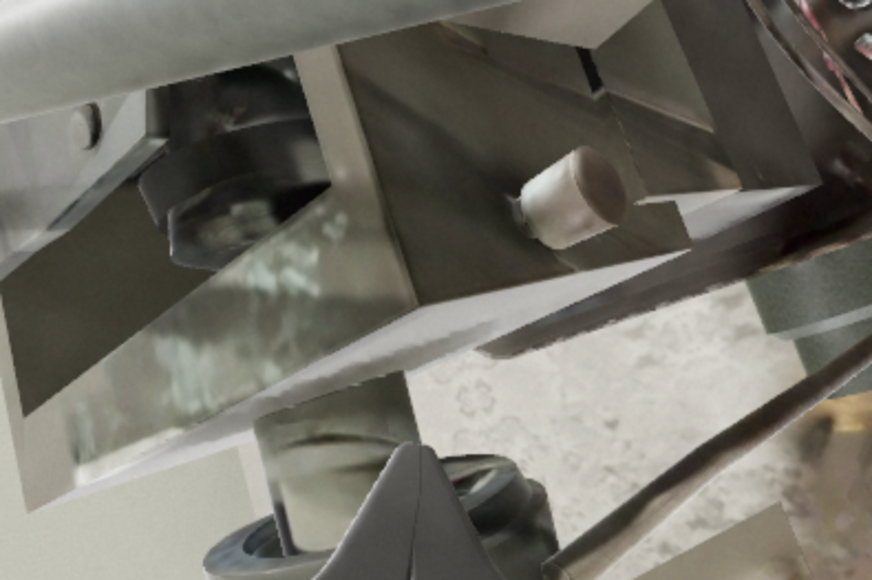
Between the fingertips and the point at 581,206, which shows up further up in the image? In the image, the point at 581,206 appears further up.
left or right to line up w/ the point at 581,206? Pretty sure it's right.
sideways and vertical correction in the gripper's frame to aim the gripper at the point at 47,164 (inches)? Aligning the claw with the point at 47,164 in the gripper's frame takes 5.5 inches to the left and 1.0 inches down.
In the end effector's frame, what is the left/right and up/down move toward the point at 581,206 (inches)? Shift 1.8 inches to the right and 0.6 inches down.
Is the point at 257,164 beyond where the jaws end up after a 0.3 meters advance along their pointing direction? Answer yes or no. No
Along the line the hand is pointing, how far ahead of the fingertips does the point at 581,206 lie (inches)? That'd be 4.9 inches.
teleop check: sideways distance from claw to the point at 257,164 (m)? Maybe 0.061 meters to the left.
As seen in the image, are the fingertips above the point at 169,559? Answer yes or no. Yes.
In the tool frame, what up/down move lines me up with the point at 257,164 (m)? Shift 0.023 meters down.
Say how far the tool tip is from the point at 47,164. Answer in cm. The point at 47,164 is 24.2 centimeters away.
